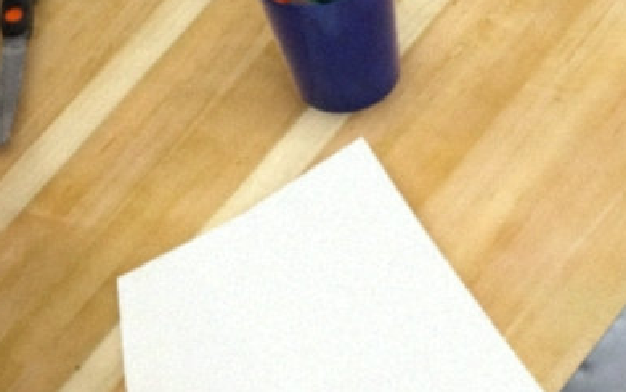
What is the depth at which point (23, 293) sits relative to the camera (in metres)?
2.132

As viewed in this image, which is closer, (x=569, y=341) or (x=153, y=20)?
(x=569, y=341)

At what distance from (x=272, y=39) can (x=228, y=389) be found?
268 mm

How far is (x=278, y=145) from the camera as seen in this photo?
2175 mm

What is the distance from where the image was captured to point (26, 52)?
2266mm

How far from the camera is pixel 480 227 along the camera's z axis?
210.4cm

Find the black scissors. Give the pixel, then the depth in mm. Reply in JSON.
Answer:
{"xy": [15, 23], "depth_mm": 2262}

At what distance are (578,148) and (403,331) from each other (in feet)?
0.520

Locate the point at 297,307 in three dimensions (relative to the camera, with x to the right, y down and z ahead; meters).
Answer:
(-0.008, 0.061, 2.086)

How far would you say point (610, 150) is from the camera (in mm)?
2127

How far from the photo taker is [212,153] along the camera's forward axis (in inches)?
85.84

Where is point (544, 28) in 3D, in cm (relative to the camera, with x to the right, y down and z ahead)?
(13.4, -9.7, 220.2)

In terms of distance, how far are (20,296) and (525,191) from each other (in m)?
0.286

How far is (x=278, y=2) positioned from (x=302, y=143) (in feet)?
0.319

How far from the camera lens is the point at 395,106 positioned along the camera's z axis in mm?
2180

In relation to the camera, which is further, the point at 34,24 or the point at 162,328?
the point at 34,24

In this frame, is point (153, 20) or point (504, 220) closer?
point (504, 220)

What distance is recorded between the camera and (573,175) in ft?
6.950
